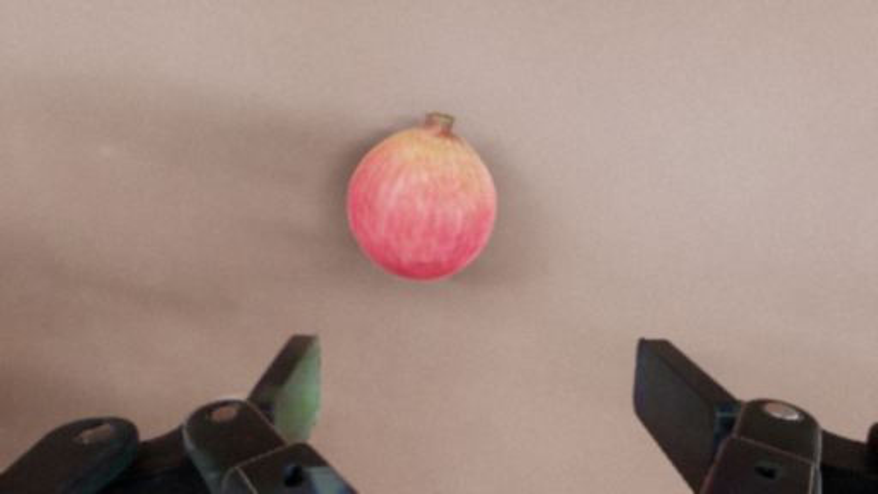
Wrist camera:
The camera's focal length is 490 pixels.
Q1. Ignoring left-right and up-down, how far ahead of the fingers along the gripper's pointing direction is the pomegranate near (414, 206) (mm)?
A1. 84 millimetres

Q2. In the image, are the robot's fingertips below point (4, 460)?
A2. no

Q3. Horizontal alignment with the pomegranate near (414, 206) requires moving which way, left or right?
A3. left

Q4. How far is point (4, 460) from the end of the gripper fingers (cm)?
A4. 37.0 centimetres

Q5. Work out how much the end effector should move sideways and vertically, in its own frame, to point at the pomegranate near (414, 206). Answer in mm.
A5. left: 23 millimetres, then up: 35 millimetres

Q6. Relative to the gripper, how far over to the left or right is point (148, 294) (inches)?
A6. left: 7.6 inches

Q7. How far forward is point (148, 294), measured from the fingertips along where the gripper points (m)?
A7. 0.156 metres

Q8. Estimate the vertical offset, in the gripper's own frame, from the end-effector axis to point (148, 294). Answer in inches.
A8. down: 1.1 inches

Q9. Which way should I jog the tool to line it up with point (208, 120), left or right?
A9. left

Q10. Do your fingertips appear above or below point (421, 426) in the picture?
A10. above

